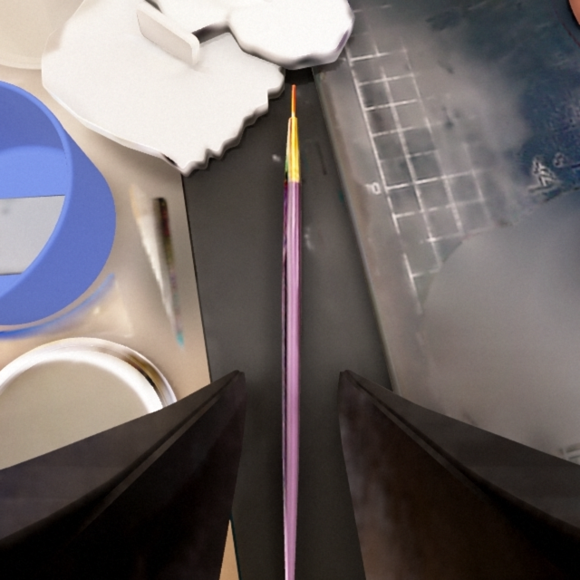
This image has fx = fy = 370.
What distance is the purple paintbrush at pixel (x=292, y=472) from the camera at, in m? Its depth is about 0.103 m.
Is the white scalloped disc at pixel (x=210, y=100) at less than 0.098 m from the camera? Answer yes or no. No.
Find the depth of the point at (x=102, y=101). (Unit: m) Around 0.125 m.
Does the point at (x=364, y=30) appear deeper in the image than the point at (x=285, y=467)? Answer yes or no. Yes.
I'd like the distance from the camera to the point at (x=539, y=409). (Unit: m) 0.109 m or so.
Give the depth of the point at (x=122, y=402) relative to the camera. (Unit: m) Somewhere near 0.127 m.
Checking: how far is the point at (x=18, y=437) from my camera right now, in m? Somewhere near 0.125 m.
